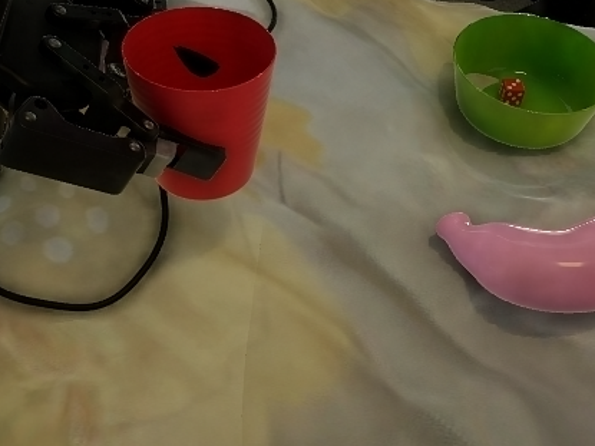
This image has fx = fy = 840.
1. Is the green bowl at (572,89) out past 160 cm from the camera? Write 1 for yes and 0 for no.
0
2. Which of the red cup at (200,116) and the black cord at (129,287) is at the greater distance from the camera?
the black cord
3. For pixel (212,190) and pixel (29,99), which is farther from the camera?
pixel (212,190)
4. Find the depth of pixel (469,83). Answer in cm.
58.3 cm
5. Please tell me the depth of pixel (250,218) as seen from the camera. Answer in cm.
52.7 cm
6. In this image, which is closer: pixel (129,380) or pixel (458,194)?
pixel (129,380)
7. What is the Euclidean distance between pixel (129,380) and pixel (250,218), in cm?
12.5 cm
